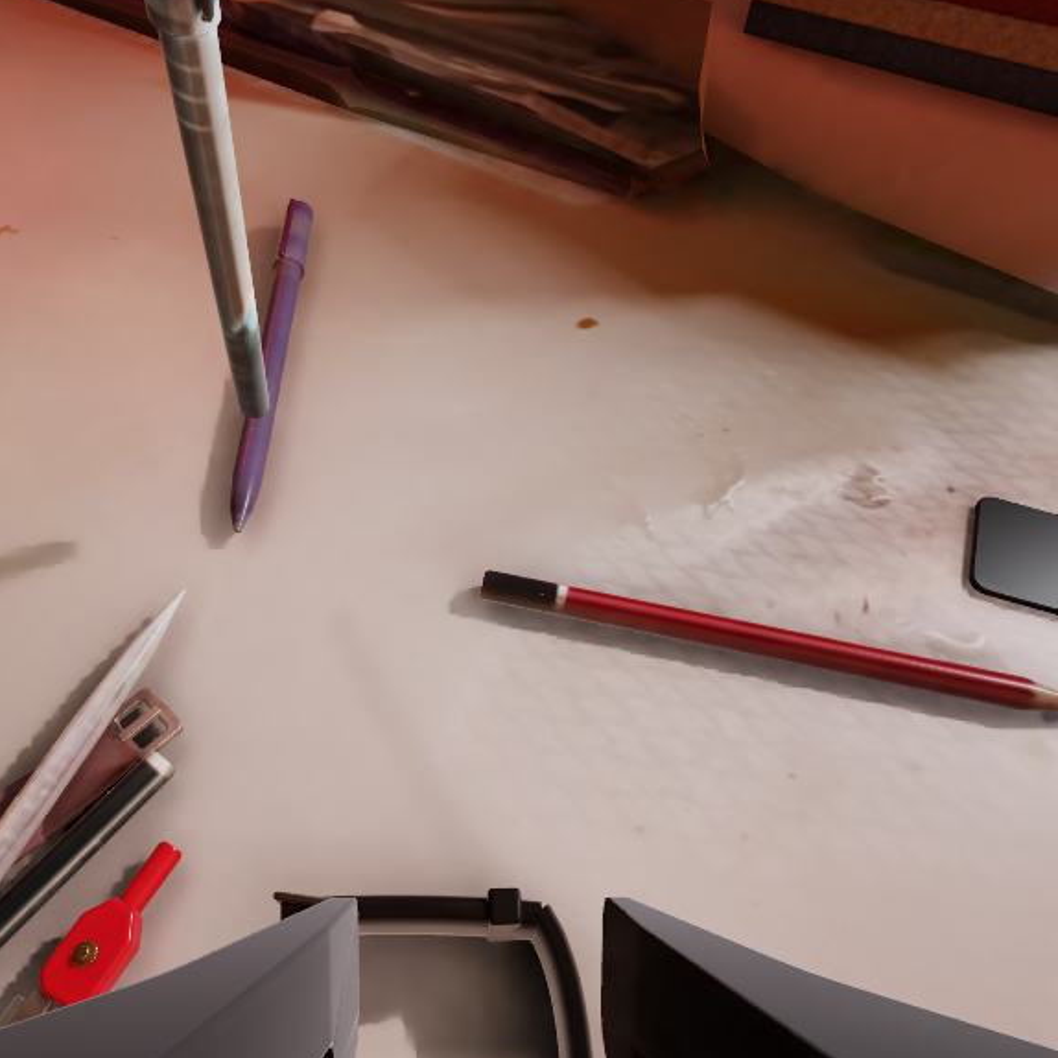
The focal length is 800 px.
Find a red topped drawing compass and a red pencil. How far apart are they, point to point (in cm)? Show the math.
Red topped drawing compass: at (80, 972), depth ≈ 17.3 cm
Red pencil: at (981, 688), depth ≈ 21.2 cm
Offset in the image plane ≈ 22.5 cm
Depth offset = 21.2 - 17.3 = 3.9 cm
Distance = √(offset in the image plane² + depth offset²) = √(22.5² + 3.9²) = 22.8 cm
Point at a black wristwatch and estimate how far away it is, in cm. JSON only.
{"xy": [504, 904], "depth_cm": 16.8}
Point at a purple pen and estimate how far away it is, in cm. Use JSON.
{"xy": [251, 443], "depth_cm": 25.5}
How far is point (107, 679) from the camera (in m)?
0.207
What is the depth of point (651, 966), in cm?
6.1
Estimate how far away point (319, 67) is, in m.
0.385
